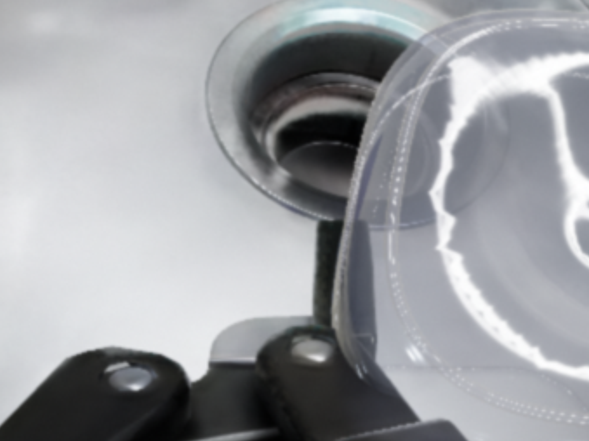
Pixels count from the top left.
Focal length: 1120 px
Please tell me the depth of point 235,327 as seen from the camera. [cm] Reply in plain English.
In this image, the depth of point 235,327 is roughly 13.6 centimeters.
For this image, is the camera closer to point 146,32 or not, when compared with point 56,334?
No.
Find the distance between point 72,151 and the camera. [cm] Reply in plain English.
The camera sees point 72,151 at a depth of 38.5 centimeters.
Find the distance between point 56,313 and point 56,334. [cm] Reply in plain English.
Between point 56,313 and point 56,334, the distance is 0.7 centimeters.
